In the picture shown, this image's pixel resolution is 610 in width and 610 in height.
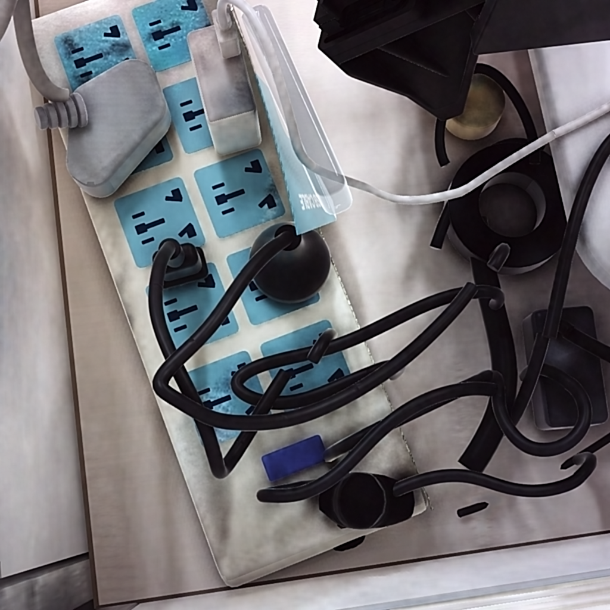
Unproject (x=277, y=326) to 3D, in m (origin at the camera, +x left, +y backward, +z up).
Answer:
(0.012, -0.438, -0.010)

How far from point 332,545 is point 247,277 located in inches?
5.39

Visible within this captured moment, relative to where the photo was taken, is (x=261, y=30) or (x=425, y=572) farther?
(x=425, y=572)

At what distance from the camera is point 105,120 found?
43.0 cm

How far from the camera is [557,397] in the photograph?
0.44 meters

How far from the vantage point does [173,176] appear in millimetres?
451

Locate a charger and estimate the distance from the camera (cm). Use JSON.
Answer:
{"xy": [215, 87], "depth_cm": 41.4}

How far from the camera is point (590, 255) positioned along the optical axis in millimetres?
417

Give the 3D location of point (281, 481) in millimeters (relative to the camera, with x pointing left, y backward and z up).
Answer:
(10, -425, -78)

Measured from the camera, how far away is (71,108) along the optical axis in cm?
42.1

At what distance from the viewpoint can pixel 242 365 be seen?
433mm

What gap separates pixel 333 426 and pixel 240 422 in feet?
0.28

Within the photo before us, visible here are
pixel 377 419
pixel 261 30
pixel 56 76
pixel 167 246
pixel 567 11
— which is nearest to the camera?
pixel 567 11

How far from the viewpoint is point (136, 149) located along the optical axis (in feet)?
1.42

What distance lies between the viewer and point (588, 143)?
42.4cm

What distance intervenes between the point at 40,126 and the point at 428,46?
171 millimetres

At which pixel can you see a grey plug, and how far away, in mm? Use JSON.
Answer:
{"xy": [111, 124], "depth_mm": 430}

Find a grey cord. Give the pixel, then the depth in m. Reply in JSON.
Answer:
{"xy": [36, 73], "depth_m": 0.410}

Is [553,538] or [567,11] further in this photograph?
[553,538]

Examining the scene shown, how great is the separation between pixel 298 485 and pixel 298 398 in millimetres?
39
